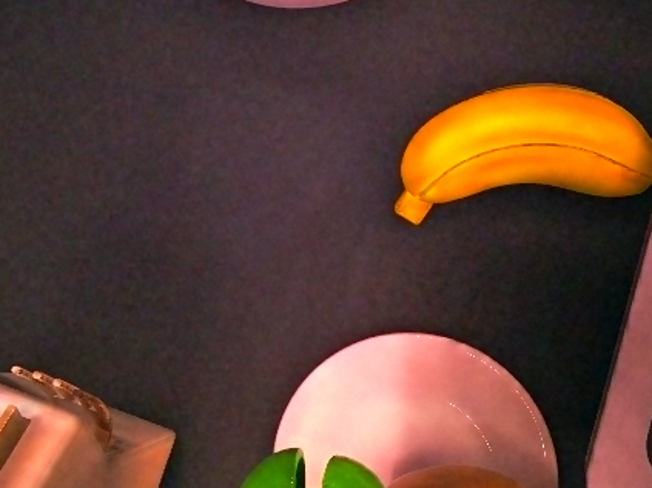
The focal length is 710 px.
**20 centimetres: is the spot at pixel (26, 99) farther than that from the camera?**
Yes.

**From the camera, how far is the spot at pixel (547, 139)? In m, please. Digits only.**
0.237

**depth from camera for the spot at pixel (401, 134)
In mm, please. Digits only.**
277

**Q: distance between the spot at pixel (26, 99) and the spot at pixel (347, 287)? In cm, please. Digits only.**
15.7

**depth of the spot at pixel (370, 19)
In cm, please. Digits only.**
28.3

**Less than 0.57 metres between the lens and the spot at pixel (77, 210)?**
Yes.

